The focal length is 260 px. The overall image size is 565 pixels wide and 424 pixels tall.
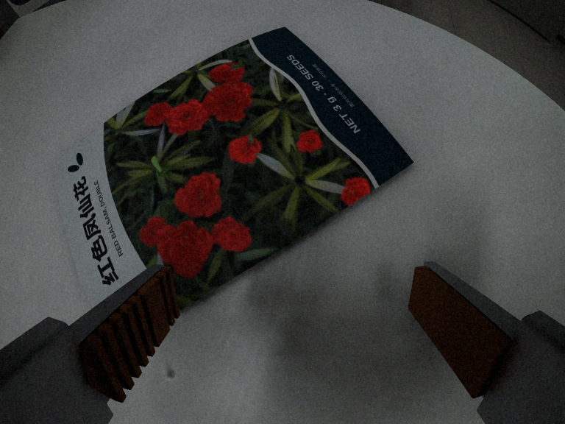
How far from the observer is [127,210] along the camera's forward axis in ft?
0.363

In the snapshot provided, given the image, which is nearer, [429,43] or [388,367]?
[388,367]

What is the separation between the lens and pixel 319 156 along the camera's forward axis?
116mm

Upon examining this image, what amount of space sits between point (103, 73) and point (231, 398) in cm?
21.5

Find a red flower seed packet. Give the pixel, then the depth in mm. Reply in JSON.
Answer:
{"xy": [216, 134], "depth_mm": 120}

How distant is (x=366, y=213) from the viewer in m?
0.114

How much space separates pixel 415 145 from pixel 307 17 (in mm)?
116

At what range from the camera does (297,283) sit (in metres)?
0.107

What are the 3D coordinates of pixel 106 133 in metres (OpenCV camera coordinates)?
(-0.101, -0.045, 0.123)

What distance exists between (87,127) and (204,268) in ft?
0.399

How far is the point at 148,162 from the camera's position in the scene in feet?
0.385

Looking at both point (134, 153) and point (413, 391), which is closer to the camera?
point (413, 391)

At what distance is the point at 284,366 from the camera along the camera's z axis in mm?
98

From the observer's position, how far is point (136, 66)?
14.0 centimetres

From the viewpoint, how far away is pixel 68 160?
11.9 centimetres

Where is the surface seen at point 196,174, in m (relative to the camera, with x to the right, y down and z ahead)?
(-0.039, -0.017, 0.115)

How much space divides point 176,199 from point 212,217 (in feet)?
0.065

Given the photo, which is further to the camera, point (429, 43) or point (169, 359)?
point (429, 43)
